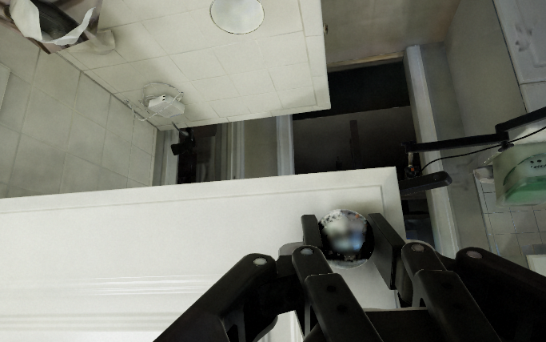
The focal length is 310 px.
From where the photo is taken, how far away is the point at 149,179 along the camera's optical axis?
106.3 cm

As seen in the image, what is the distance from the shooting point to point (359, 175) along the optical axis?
189 millimetres

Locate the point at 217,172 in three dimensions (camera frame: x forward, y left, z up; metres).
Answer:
(2.056, 0.367, -0.012)

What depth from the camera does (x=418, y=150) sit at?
858 mm

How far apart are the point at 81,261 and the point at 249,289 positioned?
153 millimetres

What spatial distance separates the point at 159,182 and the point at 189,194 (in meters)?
0.998

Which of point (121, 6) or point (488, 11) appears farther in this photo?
point (488, 11)

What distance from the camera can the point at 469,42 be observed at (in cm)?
169.7

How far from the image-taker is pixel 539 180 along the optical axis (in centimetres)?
126.1

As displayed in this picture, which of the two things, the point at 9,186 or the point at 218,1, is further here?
the point at 9,186

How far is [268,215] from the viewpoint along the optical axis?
0.617 feet

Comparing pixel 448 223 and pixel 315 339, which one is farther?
pixel 448 223

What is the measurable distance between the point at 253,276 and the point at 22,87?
78.6 cm

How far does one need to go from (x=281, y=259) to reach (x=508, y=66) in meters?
1.672

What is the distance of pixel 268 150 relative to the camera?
6.929ft

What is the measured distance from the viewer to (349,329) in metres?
0.075

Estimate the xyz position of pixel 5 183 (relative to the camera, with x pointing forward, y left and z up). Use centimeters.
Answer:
(60.7, 51.4, -2.5)
